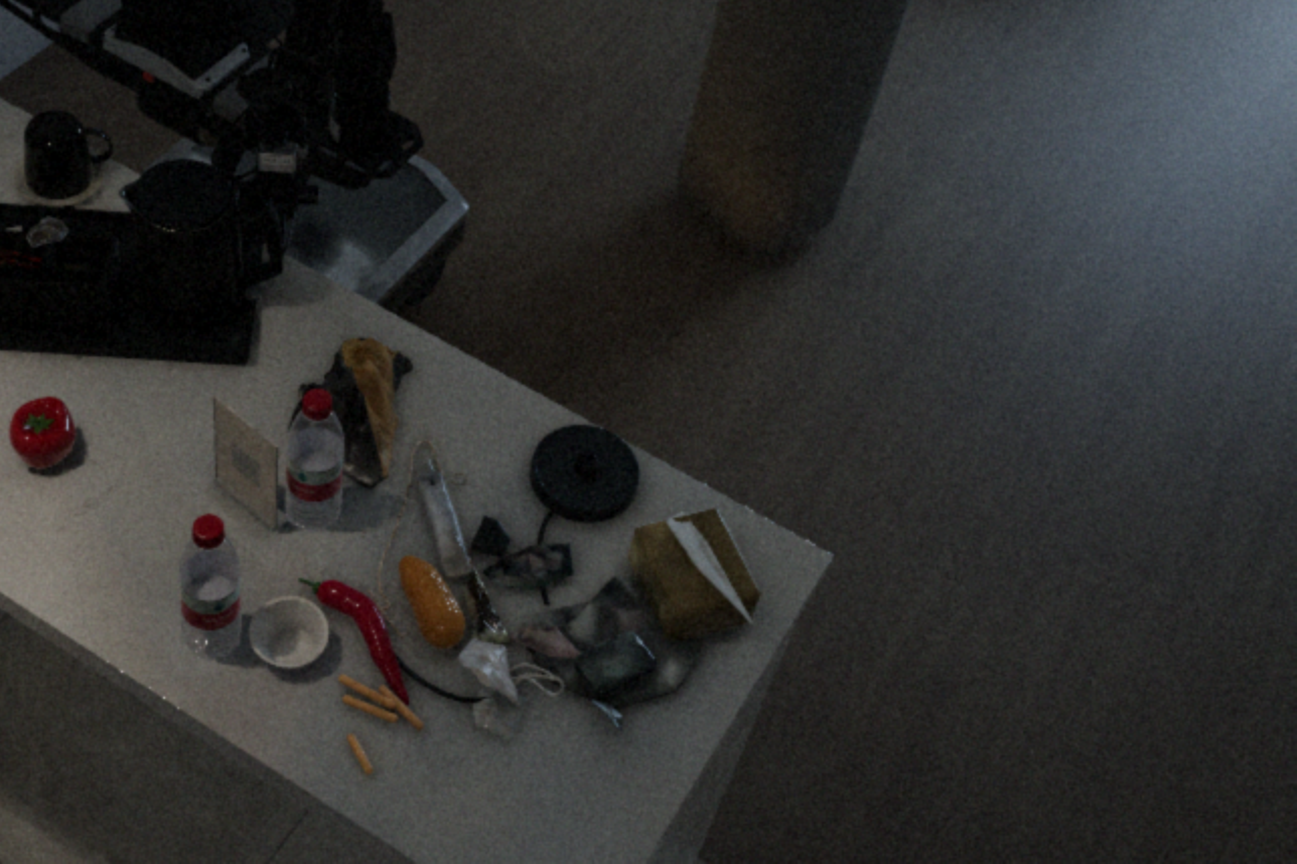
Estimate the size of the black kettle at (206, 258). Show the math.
Real span ≈ 21.3 cm
Edge pixels: (192, 159), (217, 326)
Span in pixels = √((217 - 192)² + (326 - 159)²) = 169 px
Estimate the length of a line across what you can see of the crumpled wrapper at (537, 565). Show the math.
Real span ≈ 10.1 cm
Edge pixels: (483, 572), (571, 562)
Span in pixels = √((571 - 483)² + (572 - 562)²) = 89 px
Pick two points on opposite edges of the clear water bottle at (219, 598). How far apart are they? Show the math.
Real span ≈ 6.1 cm
Edge pixels: (181, 598), (241, 598)
Span in pixels = 241 - 181 = 60 px
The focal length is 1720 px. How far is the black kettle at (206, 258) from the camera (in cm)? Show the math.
Distance from the camera = focal length · real span / span in pixels = 1720 · 21.3 / 169 = 216.8 cm
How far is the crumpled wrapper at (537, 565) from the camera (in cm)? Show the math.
Distance from the camera = focal length · real span / span in pixels = 1720 · 10.1 / 89 = 195.2 cm
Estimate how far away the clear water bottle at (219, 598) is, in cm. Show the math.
Distance from the camera = focal length · real span / span in pixels = 1720 · 6.1 / 60 = 174.9 cm
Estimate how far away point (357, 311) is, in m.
2.203
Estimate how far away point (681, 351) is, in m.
3.356
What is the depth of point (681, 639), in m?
1.909
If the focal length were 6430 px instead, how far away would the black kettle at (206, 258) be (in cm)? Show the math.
Distance from the camera = focal length · real span / span in pixels = 6430 · 21.3 / 169 = 810.4 cm
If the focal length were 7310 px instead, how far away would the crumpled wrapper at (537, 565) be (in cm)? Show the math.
Distance from the camera = focal length · real span / span in pixels = 7310 · 10.1 / 89 = 829.6 cm
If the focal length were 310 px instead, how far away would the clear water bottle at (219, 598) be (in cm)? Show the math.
Distance from the camera = focal length · real span / span in pixels = 310 · 6.1 / 60 = 31.5 cm
